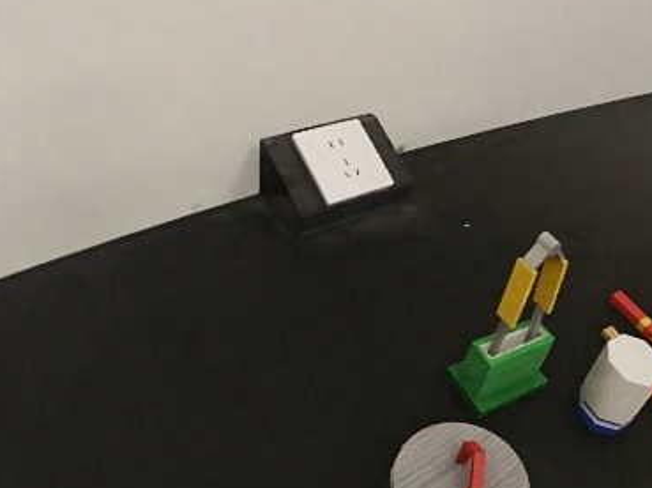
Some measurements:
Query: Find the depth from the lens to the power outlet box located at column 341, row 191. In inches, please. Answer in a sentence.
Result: The distance between the lens and the power outlet box located at column 341, row 191 is 23.8 inches.
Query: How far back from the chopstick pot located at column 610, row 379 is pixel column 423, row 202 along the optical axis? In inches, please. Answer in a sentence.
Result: The depth offset of pixel column 423, row 202 relative to the chopstick pot located at column 610, row 379 is 10.0 inches.
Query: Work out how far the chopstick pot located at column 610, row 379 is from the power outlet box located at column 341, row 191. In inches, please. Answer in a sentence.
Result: The real-world distance between the chopstick pot located at column 610, row 379 and the power outlet box located at column 341, row 191 is approximately 12.6 inches.
